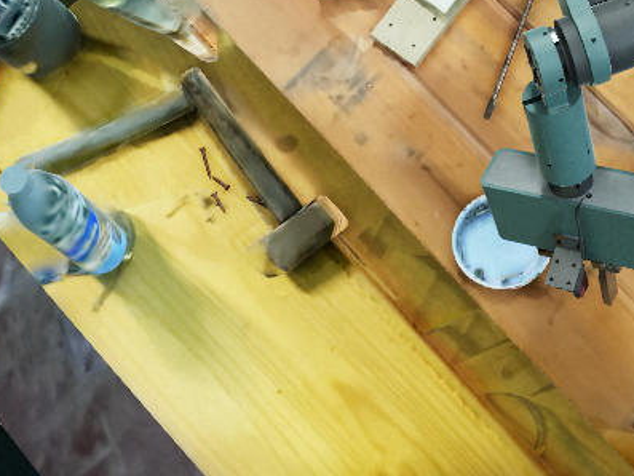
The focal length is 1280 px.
the bottle seen at (40, 202) depth: 4 feet
measured depth of the long pale plank seen at (417, 23): 4 feet
depth reading for the dark grey mallet seen at (321, 224): 5 feet
depth at the surface at (406, 206): 4 feet
the surface at (467, 61) range from camera: 4 feet
distance from camera to the surface at (575, 253): 4 feet
